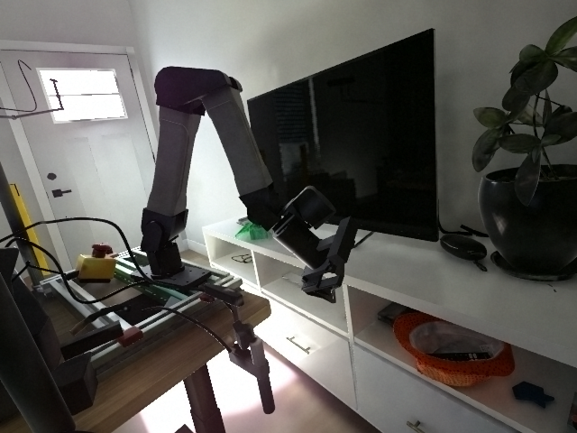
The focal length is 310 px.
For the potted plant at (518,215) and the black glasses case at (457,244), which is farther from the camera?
the black glasses case
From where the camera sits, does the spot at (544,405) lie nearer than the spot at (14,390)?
no
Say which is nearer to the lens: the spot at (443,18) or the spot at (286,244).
the spot at (286,244)
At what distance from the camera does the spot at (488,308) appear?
62.5 cm
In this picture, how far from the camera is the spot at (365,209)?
109.6 cm
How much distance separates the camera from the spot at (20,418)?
39.2 cm
